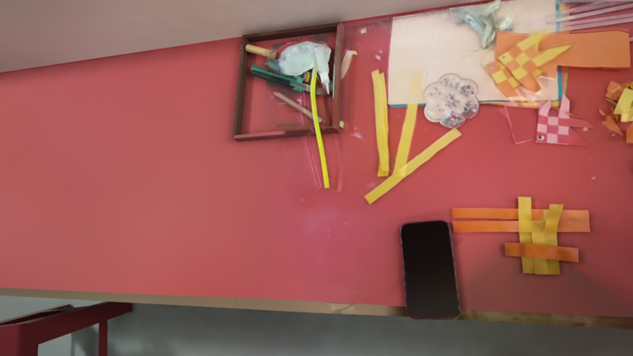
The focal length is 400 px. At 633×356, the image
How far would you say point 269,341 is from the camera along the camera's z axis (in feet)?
4.879

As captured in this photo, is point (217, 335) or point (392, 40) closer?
point (392, 40)

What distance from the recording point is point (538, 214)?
0.681 m

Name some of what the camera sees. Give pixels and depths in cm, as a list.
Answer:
- black phone (426, 273): 70.1 cm
- brown tray (241, 98): 87.1 cm
- yellow paper strip (405, 133): 77.2 cm
- pale card (427, 49): 79.3 cm

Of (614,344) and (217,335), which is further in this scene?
(217,335)

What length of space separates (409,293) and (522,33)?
0.524 metres

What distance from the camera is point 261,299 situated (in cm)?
77.8

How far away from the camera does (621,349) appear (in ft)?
3.975

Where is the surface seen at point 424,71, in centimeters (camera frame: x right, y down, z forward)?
(21.2, -20.8, 78.5)

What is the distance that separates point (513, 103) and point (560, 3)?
20.9cm

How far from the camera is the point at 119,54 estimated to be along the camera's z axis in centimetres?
100.5

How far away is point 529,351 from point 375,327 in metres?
0.483

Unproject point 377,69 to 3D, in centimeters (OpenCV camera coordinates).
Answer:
(12.3, -22.0, 81.2)

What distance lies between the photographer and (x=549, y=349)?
1258 millimetres

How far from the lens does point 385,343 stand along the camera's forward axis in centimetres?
138.2

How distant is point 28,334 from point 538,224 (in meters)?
1.487

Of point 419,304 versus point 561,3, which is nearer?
point 419,304

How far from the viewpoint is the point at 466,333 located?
1.326 meters
